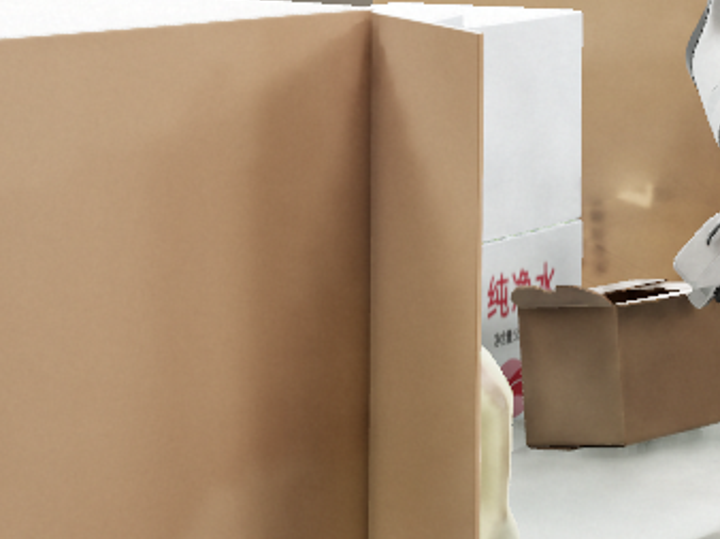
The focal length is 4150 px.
Estimate the real-world distance between the spot at (433, 508) and the small brown cardboard box @ (640, 390). Give it in feet. Digits only.
2.7
Please compare the spot at (593, 58) and the spot at (433, 508) and say which is nearer to the camera.
spot at (433, 508)
Find the real distance, not the image one, between the spot at (557, 201) and the spot at (326, 322). Give it in feet. Digits only.
3.3
